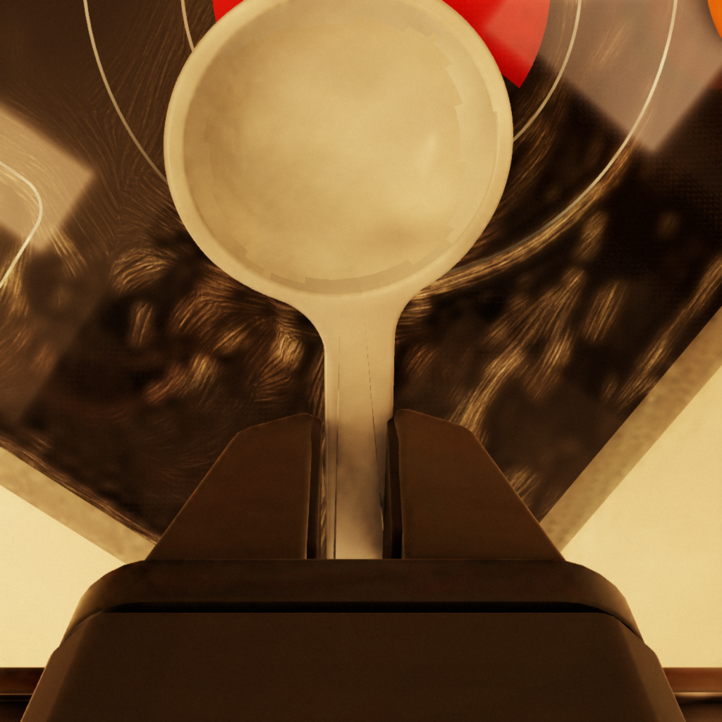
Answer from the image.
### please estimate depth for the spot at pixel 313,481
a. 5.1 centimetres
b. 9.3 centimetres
b. 9.3 centimetres

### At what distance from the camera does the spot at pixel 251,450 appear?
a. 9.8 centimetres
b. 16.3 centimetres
a. 9.8 centimetres

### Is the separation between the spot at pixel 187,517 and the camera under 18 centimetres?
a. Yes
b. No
a. Yes

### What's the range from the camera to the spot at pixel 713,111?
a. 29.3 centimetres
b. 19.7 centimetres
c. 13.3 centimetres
c. 13.3 centimetres

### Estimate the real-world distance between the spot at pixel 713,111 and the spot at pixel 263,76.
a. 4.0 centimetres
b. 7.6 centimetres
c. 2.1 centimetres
b. 7.6 centimetres

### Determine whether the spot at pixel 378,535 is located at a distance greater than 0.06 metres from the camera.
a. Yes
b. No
a. Yes

